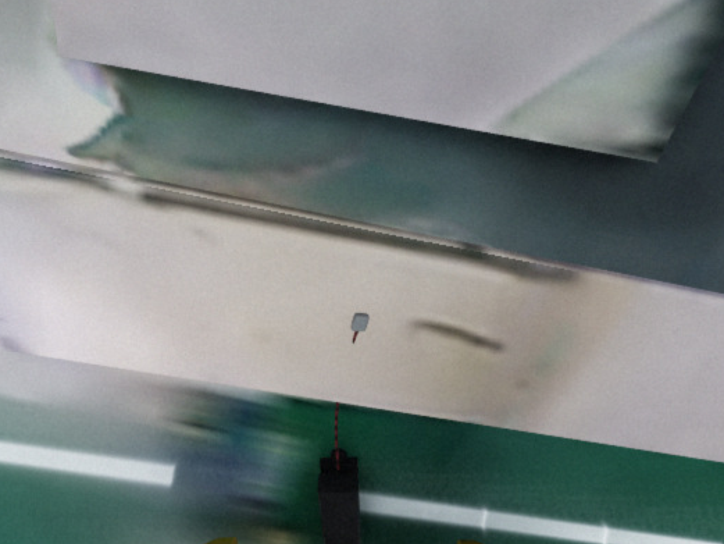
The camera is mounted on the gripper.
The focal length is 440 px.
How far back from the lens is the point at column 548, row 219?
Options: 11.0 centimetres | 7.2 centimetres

7.2 centimetres

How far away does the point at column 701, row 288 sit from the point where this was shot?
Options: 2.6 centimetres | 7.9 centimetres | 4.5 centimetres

7.9 centimetres

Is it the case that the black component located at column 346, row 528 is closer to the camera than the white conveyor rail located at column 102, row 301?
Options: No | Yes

No

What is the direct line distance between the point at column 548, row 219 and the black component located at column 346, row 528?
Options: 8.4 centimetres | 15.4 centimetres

8.4 centimetres

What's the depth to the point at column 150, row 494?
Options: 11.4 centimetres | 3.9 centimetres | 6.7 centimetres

11.4 centimetres

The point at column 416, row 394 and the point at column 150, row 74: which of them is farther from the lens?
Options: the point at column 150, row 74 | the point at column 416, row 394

the point at column 416, row 394

